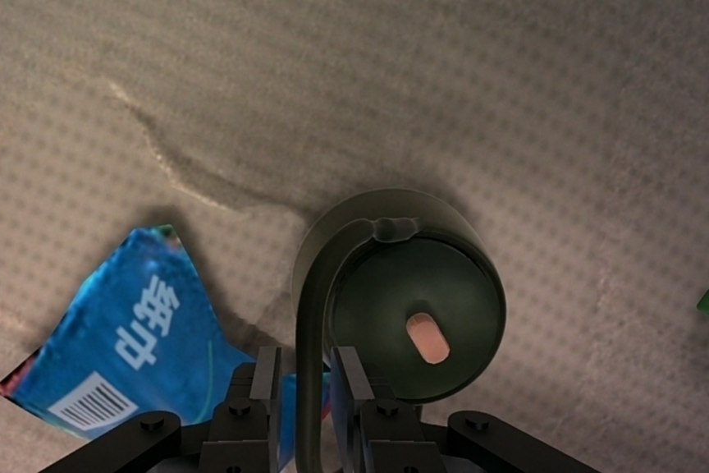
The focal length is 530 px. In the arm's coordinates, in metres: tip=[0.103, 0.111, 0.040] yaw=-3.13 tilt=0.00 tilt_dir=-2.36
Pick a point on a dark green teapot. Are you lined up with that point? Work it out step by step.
Dark green teapot: at (436, 292)
Where the gripper would land: (300, 302)
Gap right in the image ≈ 0.051 m
Gap up in the image ≈ 0.014 m
Image right, in the arm's axes = (cos(yaw), sin(yaw)) = (cos(-3.13), sin(-3.13)) = (-1.000, -0.012)
Image up, in the arm's axes = (-sin(yaw), cos(yaw)) = (0.012, -1.000)
Move = gap right × image right + gap up × image up = 0.051 × (-1.000, -0.012) + 0.014 × (0.012, -1.000) = (-0.051, -0.015) m
New position = tip + move = (0.103, 0.111) + (-0.051, -0.015) = (0.052, 0.096) m
Length of the move = √((-0.051)² + (-0.015)²) = 0.053 m
Lined up (within 0.02 m)? 0.053 ≥ 0.02, so no
